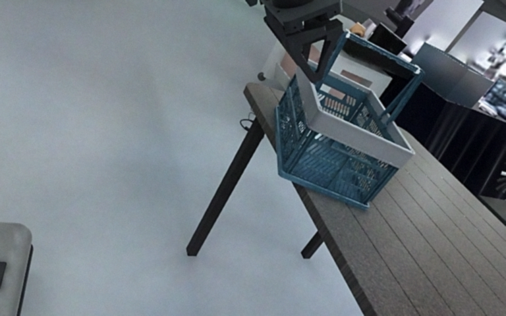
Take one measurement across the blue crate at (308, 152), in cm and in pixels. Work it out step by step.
Real span ≈ 29.7 cm
Edge pixels: (314, 190), (386, 50)
Apparent span = √((386 - 314)² + (190 - 50)²) = 157 px
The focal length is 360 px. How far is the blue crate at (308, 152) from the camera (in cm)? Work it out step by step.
Depth = focal length × real span / apparent span = 360 × 29.7 / 157 = 68.1 cm
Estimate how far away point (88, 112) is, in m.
1.682
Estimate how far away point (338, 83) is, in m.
0.863
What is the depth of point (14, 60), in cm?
174.4
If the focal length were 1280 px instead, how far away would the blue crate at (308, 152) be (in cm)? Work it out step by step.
Depth = focal length × real span / apparent span = 1280 × 29.7 / 157 = 242.1 cm
